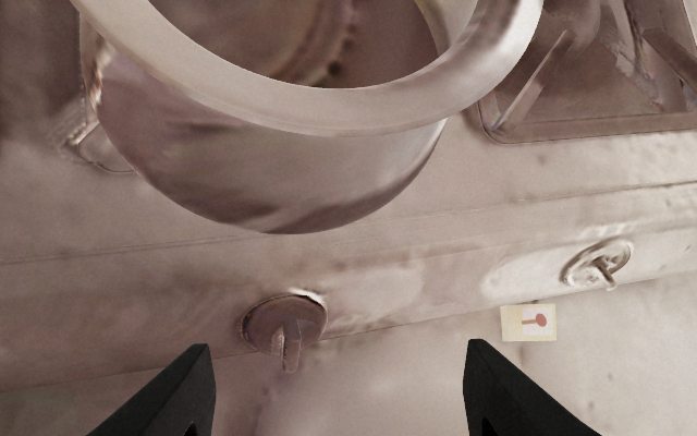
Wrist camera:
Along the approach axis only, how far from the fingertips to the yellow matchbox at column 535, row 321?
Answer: 27.1 centimeters
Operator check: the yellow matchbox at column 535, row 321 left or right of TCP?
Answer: right
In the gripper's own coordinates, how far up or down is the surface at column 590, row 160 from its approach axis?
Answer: down 6.3 centimeters
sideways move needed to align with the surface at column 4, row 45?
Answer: left 17.7 centimeters
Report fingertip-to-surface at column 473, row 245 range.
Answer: 23.2 centimeters
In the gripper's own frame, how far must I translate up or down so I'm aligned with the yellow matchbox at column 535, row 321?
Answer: down 22.2 centimeters
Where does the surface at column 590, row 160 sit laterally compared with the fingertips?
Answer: right 16.8 centimeters
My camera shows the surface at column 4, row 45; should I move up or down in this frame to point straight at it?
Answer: up
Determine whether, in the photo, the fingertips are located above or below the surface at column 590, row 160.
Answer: below
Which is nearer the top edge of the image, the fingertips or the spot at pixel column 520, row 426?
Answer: the fingertips
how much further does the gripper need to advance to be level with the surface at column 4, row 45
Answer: 21.5 centimeters
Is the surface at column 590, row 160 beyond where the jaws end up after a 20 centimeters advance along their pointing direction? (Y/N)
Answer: Y
